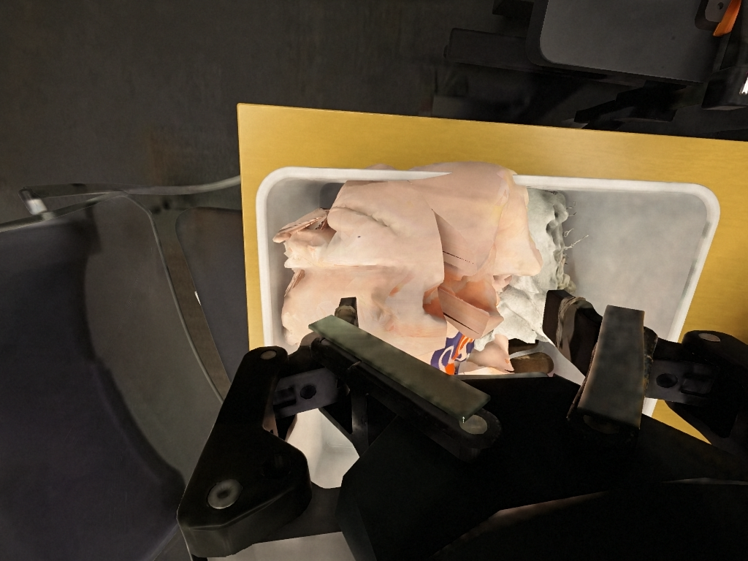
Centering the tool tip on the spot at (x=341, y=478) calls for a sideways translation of 7.7 cm left.
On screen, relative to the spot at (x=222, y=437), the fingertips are higher.
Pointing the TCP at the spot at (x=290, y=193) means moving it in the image up.
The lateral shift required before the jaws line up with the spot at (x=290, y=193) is 9.9 cm left.
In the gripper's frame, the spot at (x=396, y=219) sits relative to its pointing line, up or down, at 3.6 cm up.
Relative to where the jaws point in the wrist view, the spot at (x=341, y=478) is 30.8 cm down.
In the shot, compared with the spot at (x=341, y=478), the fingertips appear higher.
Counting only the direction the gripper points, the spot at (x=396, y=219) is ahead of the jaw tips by 2.5 cm.
